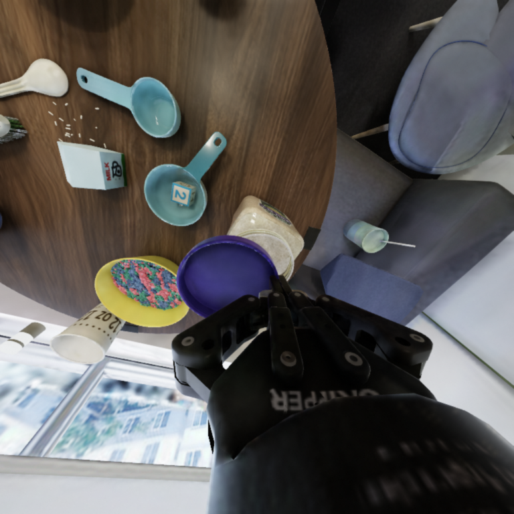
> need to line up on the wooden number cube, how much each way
5.2 inches to the left and 3.9 inches up.
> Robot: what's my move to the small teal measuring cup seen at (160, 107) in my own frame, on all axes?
6.0 inches to the left, 8.5 inches up and 6.2 inches forward.
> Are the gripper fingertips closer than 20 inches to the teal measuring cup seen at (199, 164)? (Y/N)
Y.
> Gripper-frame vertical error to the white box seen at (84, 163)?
5.1 inches up.
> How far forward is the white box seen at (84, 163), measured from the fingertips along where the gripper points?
4.5 inches.
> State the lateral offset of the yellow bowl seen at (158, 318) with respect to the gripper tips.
9.2 inches to the left.
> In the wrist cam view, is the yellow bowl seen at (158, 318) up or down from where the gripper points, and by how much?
6.7 inches down.
